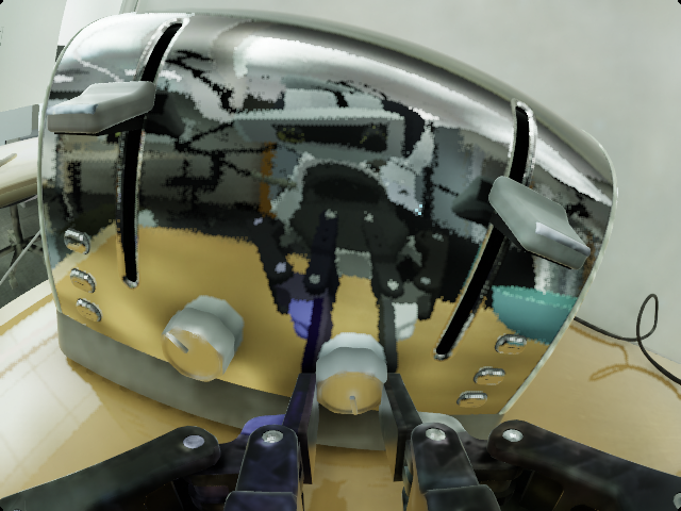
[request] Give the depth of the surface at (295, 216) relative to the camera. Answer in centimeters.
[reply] 8cm
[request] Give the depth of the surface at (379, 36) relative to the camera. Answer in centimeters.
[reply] 7cm
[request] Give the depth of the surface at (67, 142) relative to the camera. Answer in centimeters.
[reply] 7cm
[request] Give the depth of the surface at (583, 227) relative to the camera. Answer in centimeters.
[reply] 8cm
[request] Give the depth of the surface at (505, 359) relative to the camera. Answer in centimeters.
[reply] 11cm
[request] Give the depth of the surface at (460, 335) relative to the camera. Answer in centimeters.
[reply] 10cm
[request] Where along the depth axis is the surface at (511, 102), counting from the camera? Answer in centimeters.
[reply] 8cm
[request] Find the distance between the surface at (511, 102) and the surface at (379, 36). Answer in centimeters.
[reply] 5cm
